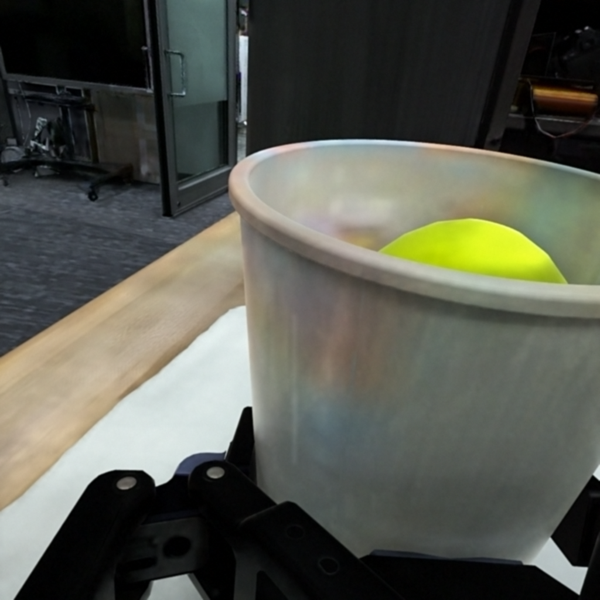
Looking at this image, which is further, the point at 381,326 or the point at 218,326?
the point at 218,326

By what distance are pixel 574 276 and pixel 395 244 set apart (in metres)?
0.052

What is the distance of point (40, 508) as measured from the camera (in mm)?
192

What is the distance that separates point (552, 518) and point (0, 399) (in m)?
0.285

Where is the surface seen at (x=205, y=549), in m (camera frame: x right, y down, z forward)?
(-0.021, 0.056, 0.100)

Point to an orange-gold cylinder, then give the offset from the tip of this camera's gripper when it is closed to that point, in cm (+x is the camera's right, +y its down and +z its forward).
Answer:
[579,104], offset (40.6, -35.0, 53.6)

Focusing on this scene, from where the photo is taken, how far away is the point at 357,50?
2.279ft

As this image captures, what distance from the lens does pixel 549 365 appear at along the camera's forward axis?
0.062 meters

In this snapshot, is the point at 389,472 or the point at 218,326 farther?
the point at 218,326

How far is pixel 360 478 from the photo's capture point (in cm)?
8.3

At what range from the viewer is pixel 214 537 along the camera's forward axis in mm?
100

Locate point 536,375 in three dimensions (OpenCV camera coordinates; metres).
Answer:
(0.033, 0.011, 0.063)

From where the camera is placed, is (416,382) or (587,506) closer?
(416,382)

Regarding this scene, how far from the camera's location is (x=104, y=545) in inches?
3.11

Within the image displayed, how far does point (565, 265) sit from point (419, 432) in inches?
3.17

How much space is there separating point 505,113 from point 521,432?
0.770m

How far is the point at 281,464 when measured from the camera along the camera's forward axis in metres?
0.101

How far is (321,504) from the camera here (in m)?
0.094
